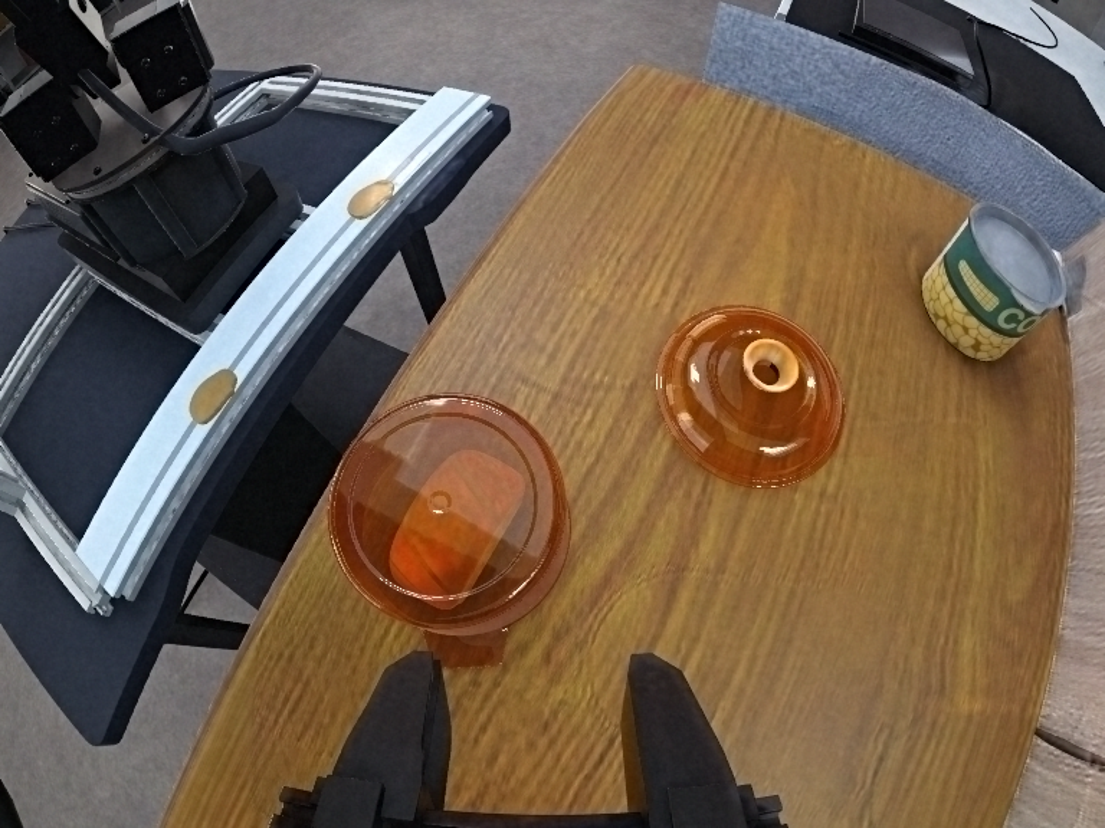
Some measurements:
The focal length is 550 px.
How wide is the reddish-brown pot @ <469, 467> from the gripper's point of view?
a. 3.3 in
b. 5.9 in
a.
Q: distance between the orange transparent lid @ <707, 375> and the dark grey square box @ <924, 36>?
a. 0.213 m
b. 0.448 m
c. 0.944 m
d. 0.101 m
b.
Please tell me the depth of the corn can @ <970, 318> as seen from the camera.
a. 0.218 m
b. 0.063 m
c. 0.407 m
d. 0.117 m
a.
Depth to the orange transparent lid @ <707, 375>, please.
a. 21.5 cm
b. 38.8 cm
a.
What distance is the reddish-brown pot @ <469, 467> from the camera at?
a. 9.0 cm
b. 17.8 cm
b.
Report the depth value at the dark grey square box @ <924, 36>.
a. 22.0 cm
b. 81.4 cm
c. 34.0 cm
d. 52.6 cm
c.
